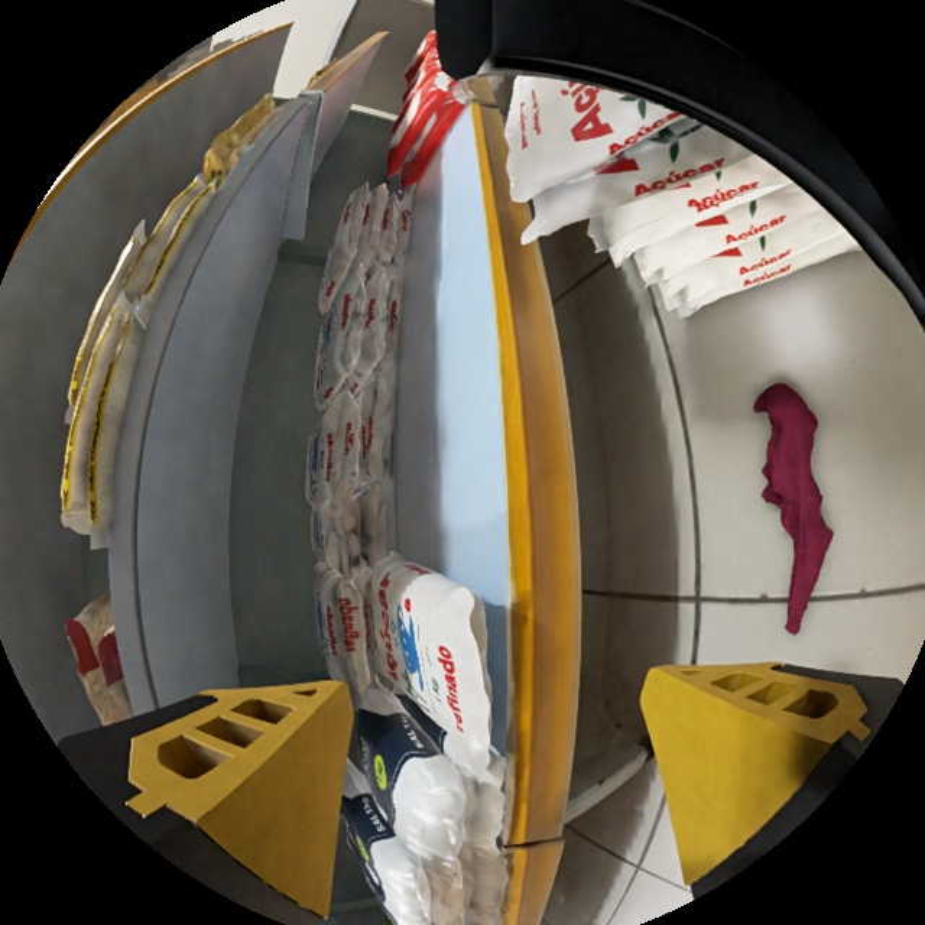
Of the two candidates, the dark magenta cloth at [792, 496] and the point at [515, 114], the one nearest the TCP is the dark magenta cloth.
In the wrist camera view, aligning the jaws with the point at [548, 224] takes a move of 1.8 inches right and 8.1 inches up.
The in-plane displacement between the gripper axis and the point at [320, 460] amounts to 7.8 inches left and 1.1 inches up.
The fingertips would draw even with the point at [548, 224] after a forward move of 5.3 inches.
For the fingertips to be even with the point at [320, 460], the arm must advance 14.0 inches.
